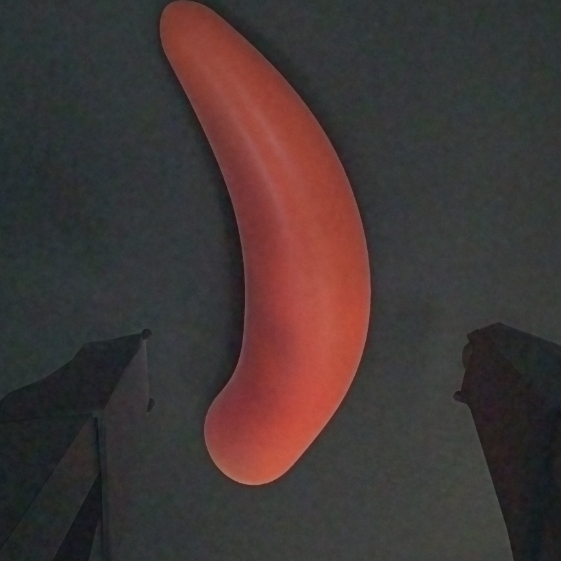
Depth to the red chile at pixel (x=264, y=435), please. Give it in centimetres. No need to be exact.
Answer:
Maybe 12cm.
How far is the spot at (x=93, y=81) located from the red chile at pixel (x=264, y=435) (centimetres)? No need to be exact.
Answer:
About 7cm, straight-line.
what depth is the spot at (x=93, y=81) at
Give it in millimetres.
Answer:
Somewhere near 94mm.
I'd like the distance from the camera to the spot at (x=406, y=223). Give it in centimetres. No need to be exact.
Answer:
About 11cm.
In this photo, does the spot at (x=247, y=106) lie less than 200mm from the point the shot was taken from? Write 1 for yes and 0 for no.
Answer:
1
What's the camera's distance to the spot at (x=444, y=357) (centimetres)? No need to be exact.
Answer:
About 13cm.
